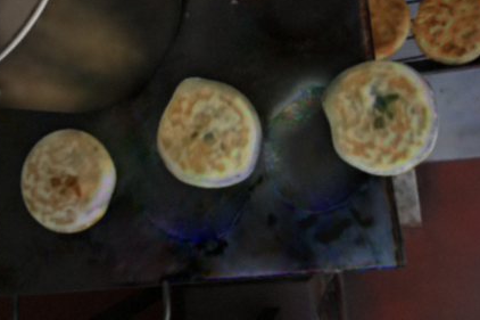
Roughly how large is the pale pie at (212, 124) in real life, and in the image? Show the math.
Actual span ≈ 12.1 cm
Endpoints: (197, 186), (223, 83)
Span in the image = sqrt((223 - 197)^2 + (186 - 83)^2) = 106 px
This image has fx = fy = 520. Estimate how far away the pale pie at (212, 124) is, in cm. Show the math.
Distance = focal length * actual span / span in the image = 520 * 12.1 / 106 = 59.4 cm
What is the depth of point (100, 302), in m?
1.581
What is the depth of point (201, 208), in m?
0.611
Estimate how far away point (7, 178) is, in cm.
66.6
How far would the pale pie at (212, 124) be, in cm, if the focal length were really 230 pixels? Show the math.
Distance = focal length * actual span / span in the image = 230 * 12.1 / 106 = 26.3 cm
